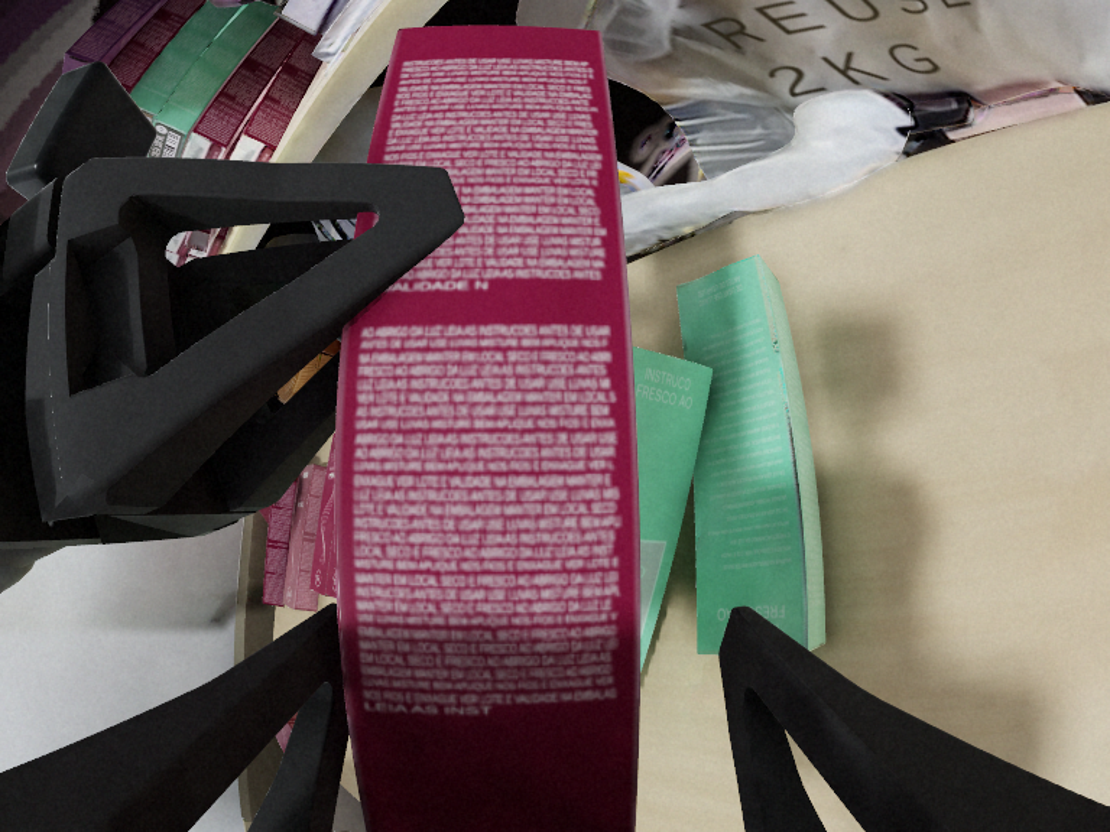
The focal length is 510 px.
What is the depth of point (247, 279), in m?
0.106
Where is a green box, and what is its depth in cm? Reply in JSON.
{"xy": [775, 545], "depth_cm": 17.7}
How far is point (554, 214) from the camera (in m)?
0.084
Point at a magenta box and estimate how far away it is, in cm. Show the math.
Location: (483, 452)
Opposite edges: (335, 429), (637, 429)
Size in pixels = 637 − 335 = 302 px
True size ≈ 4.8 cm
Distance from the camera = focal length × true size ÷ size in pixels = 510 × 4.8 ÷ 302 = 8.1 cm
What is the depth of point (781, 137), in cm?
23.7
